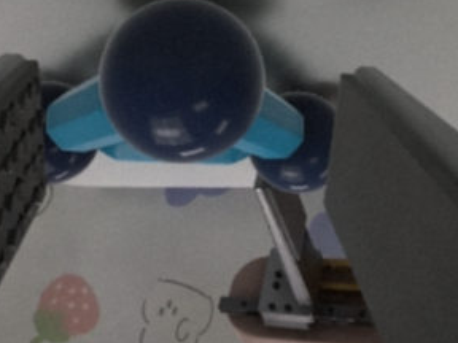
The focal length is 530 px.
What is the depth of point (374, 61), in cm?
14.9
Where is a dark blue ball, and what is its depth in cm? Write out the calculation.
Pixel: (174, 83)
Edge pixels: (98, 80), (265, 80)
Size in pixels = 265 - 98 = 167 px
Actual size ≈ 3.2 cm
Depth = focal length × actual size / size in pixels = 530 × 3.2 / 167 = 10.2 cm
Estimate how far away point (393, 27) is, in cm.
12.5
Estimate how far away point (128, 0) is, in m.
0.115
